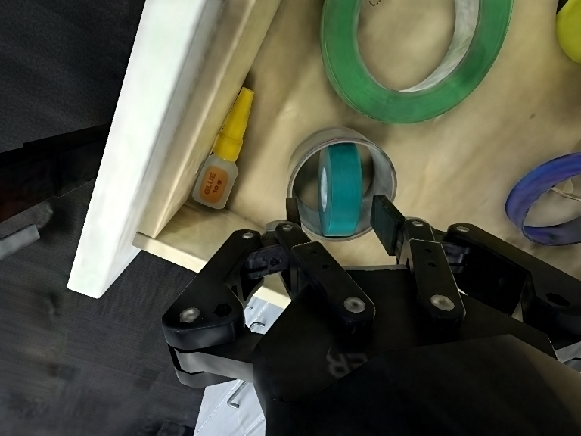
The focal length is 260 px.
Q1. right of the claw: the spot at (579, 269)? (Y/N)
A1. Y.

Q2. what's the side-to-side gap from the fingers to the blue tape located at (517, 201)
Answer in centimeters. Roughly is fine.
A2. right 18

Q3. how far left-right is the large green tape roll located at (474, 57) relative to the hand
Answer in centimeters. Roughly is fine.
A3. right 9

